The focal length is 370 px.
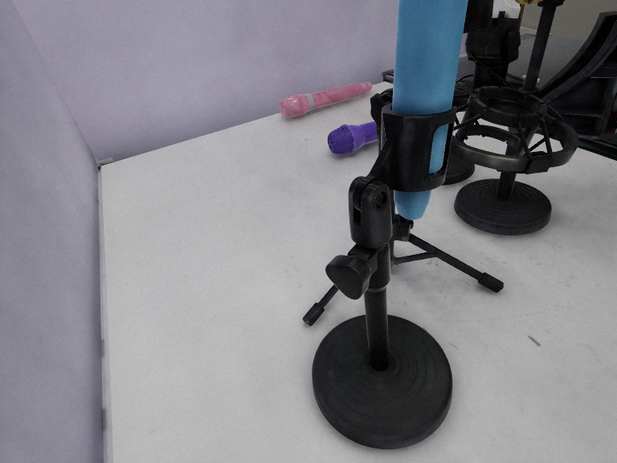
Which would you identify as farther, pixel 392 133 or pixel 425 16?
pixel 392 133

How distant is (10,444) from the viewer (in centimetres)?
20.1

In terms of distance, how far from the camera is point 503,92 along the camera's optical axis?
270 millimetres

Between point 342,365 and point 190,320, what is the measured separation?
17.9 centimetres

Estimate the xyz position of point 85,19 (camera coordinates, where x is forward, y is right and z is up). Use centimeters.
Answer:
(67.1, -40.6, 38.5)

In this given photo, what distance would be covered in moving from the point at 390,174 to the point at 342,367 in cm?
17.4

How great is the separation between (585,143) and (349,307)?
1.662 ft

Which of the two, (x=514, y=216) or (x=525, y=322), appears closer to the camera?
(x=525, y=322)

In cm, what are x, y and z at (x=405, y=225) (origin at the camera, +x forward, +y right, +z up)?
(37.1, 9.7, 0.6)

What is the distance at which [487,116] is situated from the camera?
24.3cm

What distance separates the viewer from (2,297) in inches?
9.76

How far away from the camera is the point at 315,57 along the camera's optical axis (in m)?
0.899

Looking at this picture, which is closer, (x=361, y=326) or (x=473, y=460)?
(x=473, y=460)

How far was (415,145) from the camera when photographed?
200 millimetres

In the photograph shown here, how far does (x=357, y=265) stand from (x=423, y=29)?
123 millimetres

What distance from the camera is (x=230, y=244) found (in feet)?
1.610

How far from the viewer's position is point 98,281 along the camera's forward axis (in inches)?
18.55
